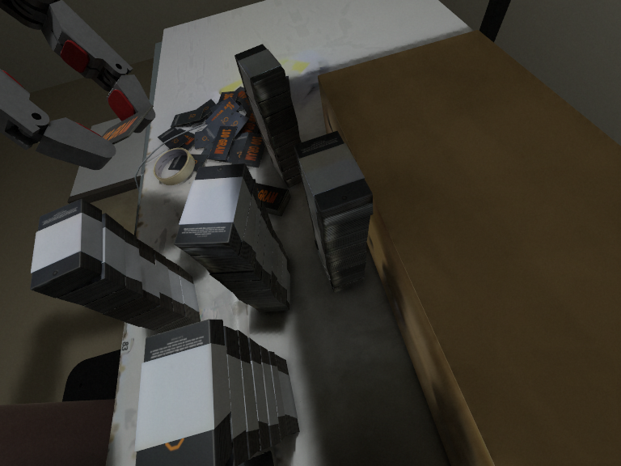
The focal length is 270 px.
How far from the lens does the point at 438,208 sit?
1.048 ft

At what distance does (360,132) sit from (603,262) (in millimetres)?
309

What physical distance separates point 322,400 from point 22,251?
2105mm

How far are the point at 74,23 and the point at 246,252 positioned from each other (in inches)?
11.04

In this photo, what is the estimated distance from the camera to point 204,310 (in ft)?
1.487

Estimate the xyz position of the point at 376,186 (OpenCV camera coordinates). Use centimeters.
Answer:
(8.5, -6.0, 34.8)

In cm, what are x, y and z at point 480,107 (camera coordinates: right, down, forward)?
(24.6, -18.2, 39.1)

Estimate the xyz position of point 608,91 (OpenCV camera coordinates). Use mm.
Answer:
(941, -445, 854)

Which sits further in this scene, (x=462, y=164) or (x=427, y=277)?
(x=462, y=164)

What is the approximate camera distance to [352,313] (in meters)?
0.416

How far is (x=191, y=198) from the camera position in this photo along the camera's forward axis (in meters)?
0.255

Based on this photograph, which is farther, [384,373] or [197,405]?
[384,373]

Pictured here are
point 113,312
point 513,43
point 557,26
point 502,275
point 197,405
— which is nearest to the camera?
point 197,405

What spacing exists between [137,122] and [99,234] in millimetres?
131

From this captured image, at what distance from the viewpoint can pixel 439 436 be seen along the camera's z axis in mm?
330

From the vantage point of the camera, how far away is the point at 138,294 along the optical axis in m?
0.322

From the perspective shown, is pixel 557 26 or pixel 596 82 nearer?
pixel 596 82

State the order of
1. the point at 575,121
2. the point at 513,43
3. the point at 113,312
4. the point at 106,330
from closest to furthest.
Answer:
1. the point at 113,312
2. the point at 575,121
3. the point at 513,43
4. the point at 106,330

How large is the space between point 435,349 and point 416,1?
1.060 meters

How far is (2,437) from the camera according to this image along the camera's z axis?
48.3 cm

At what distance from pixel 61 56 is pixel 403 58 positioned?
48.1 cm

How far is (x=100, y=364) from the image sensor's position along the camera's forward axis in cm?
94.2

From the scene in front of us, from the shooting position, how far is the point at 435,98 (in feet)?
1.359
